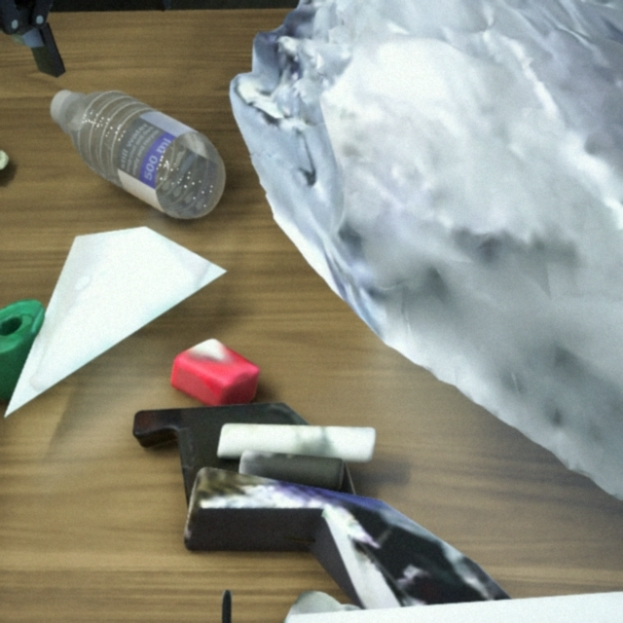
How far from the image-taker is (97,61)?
1442 mm

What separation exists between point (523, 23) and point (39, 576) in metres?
0.40

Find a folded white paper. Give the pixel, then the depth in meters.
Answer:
(103, 284), 1.169 meters

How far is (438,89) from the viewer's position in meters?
1.00

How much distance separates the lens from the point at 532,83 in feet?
3.25

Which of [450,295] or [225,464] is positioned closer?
[450,295]

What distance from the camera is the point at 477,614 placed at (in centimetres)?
92.6

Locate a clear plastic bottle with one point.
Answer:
(144, 168)

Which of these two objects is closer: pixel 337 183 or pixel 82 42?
pixel 337 183

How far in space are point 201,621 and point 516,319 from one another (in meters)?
0.24

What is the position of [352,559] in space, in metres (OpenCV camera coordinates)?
(0.022, 0.130, 1.013)

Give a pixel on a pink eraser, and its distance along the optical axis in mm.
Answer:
(204, 372), 1146 mm

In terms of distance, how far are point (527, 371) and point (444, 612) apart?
0.13 m

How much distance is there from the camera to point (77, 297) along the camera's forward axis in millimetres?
1171

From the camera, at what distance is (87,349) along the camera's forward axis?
1150mm

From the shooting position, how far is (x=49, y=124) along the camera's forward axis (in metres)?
1.39

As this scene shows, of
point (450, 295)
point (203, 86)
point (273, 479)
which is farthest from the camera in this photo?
point (203, 86)

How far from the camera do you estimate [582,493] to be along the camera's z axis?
1075mm

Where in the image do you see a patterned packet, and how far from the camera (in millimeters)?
(387, 543), 1003 millimeters

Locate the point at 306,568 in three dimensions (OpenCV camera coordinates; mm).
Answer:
(-3, 141, 1055)

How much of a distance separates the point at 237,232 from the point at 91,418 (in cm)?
18.5
